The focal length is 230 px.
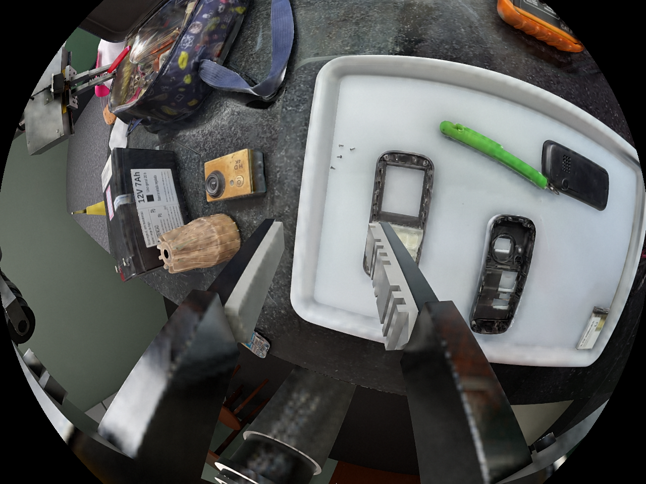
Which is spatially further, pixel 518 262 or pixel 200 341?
pixel 518 262

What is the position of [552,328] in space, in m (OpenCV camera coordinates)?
(0.230, 0.087, 0.129)

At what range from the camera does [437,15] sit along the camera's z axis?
0.372ft

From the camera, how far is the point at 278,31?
158mm

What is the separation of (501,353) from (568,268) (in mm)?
103

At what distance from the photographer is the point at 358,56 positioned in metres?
0.14

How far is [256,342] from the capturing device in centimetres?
25.0

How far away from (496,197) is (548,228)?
0.06 m

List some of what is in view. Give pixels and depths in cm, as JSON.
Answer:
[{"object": "black phone back cover", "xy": [561, 180], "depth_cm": 10.4}, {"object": "light brown holder", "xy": [213, 235], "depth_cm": 19.7}, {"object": "black battery", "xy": [148, 197], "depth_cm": 20.4}]

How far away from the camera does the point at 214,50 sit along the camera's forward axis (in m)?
0.17

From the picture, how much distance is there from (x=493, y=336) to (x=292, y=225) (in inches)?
8.68

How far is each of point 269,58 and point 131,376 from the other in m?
0.27

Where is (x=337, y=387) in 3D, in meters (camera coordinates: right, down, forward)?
(0.029, 0.297, 0.393)

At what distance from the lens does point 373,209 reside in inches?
6.61

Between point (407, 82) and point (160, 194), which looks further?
point (160, 194)

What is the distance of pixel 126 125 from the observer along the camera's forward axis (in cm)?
29.5

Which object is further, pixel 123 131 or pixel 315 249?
pixel 123 131

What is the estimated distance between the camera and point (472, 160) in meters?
0.14
